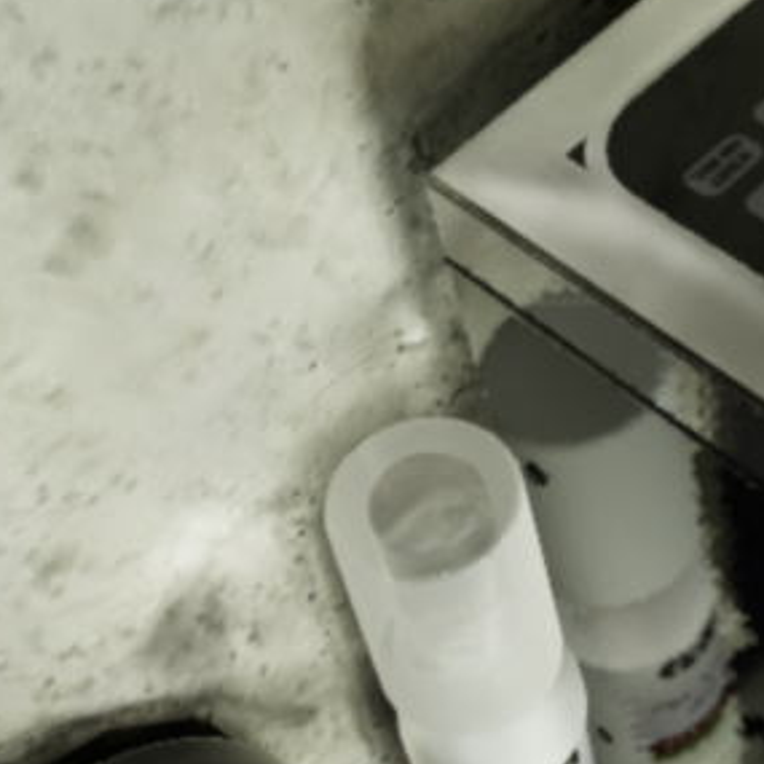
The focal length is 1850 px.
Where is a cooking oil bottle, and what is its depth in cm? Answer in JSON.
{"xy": [430, 516], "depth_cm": 45.1}
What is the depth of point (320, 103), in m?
0.396
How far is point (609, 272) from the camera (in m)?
0.365
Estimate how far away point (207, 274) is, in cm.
40.1
